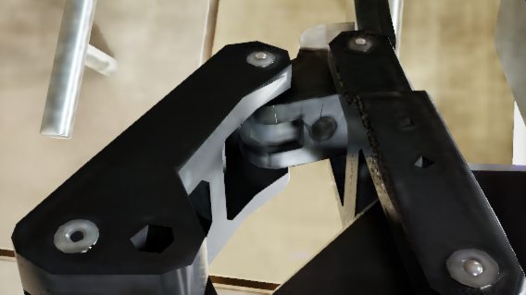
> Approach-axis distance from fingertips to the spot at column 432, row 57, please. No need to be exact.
0.09 meters
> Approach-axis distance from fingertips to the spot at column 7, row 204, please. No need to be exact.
0.07 meters
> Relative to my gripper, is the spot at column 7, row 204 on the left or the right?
Left
